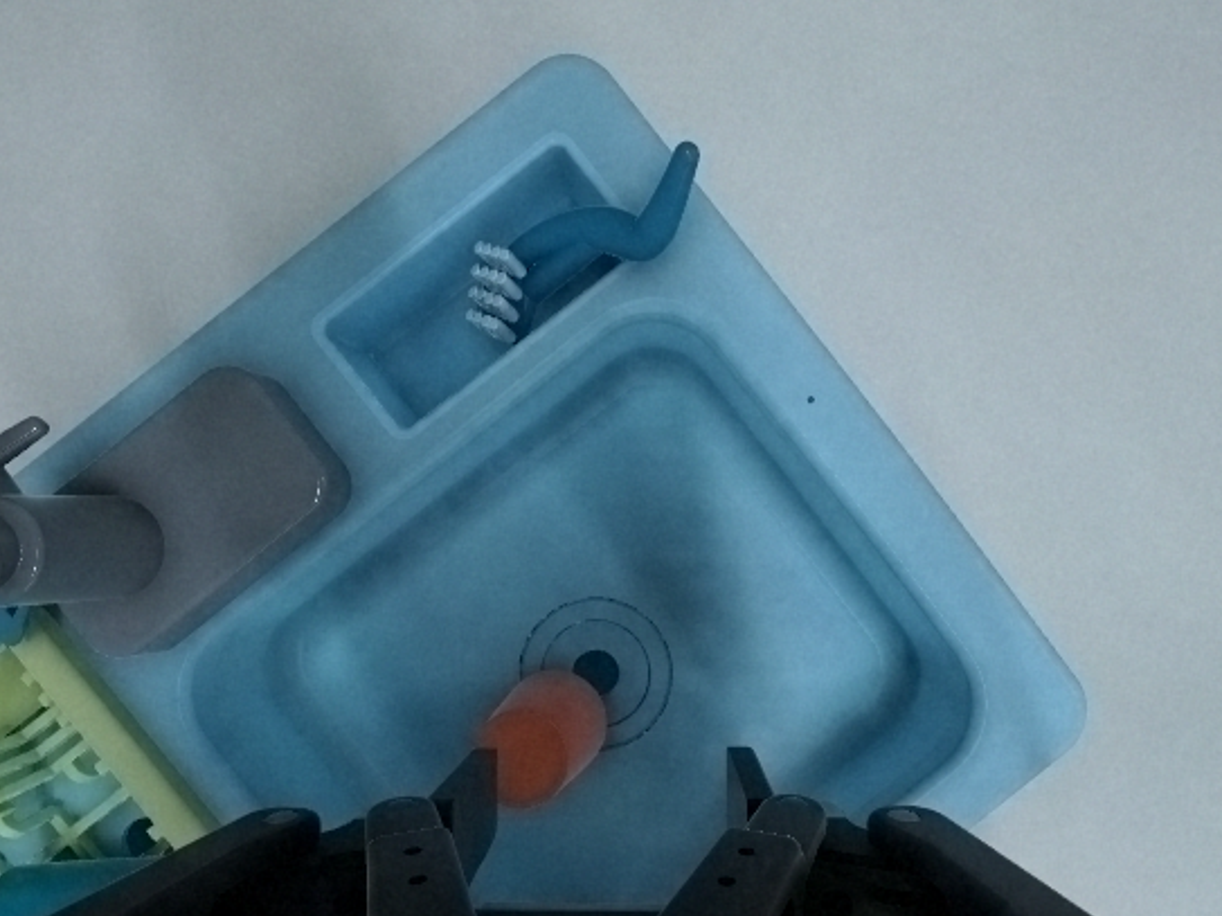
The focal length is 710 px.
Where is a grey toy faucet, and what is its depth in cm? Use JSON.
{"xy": [201, 494], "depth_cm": 19.5}
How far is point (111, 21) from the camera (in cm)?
30.4
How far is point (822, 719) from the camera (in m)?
0.27
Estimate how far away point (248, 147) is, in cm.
30.5
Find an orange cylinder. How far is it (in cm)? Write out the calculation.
Pixel: (543, 761)
Edges: (503, 702), (576, 775)
Span in the image = sqrt((576 - 503)^2 + (775 - 702)^2) = 103 px
Physical span ≈ 3.3 cm
Distance from the camera = focal length * physical span / span in the image = 710 * 3.3 / 103 = 22.7 cm
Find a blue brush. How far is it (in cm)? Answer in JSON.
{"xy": [561, 259], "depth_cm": 21.1}
